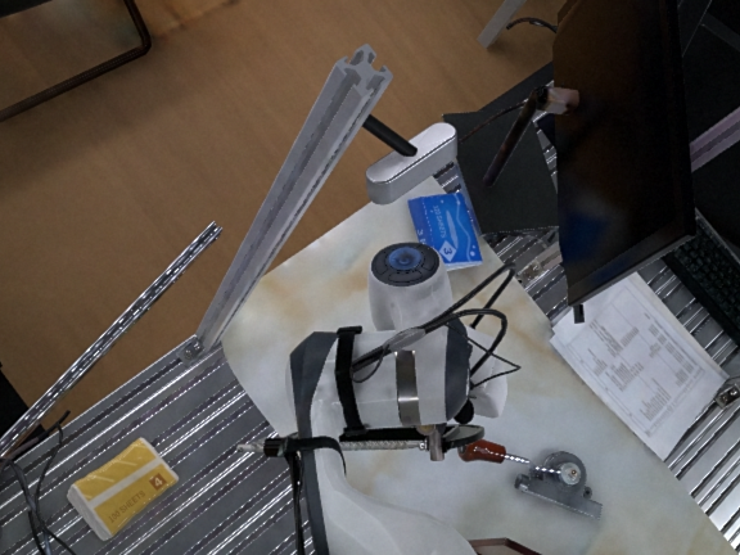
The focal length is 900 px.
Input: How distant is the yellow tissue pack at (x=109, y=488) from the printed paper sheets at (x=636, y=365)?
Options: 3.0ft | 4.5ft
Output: 3.0ft
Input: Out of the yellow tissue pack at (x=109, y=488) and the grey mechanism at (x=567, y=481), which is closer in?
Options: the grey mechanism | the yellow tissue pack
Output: the yellow tissue pack
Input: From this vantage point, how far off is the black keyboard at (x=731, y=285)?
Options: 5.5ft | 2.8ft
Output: 5.5ft
